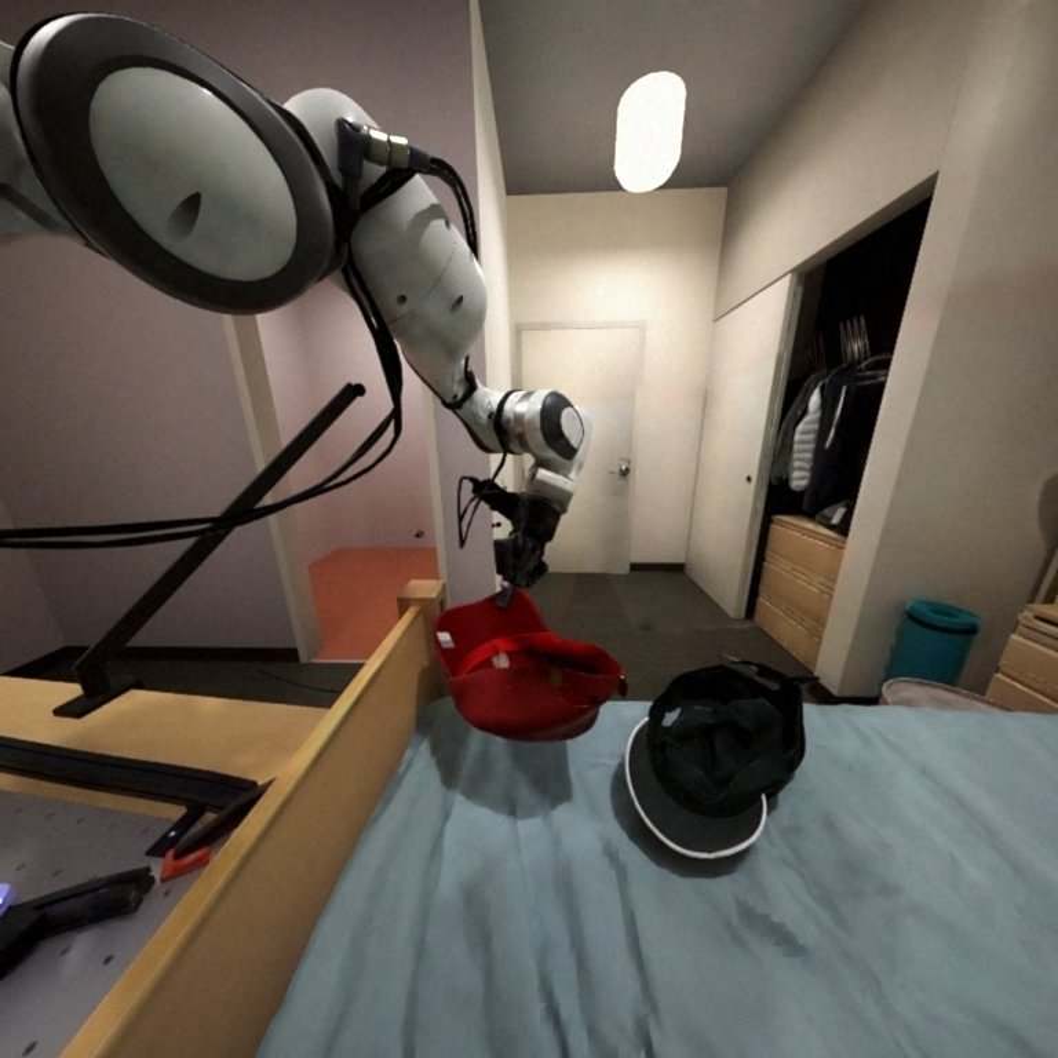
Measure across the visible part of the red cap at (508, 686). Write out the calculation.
True size ≈ 15.5 cm
Edge pixels: (477, 729), (549, 632)
Apparent size = √((549 − 477)² + (729 − 632)²) = 121 px
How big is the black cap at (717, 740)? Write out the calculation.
True size ≈ 24.6 cm
Edge pixels: (689, 855), (738, 659)
Apparent size = √((738 − 689)² + (855 − 659)²) = 202 px
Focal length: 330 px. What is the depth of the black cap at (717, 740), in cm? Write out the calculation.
Distance from the camera = focal length × true size ÷ apparent size = 330 × 24.6 ÷ 202 = 40.2 cm
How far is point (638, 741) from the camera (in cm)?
42.2
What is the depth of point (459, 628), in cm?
49.5
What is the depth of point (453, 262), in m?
0.28
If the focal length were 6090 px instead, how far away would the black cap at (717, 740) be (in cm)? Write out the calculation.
Distance from the camera = focal length × true size ÷ apparent size = 6090 × 24.6 ÷ 202 = 741.7 cm
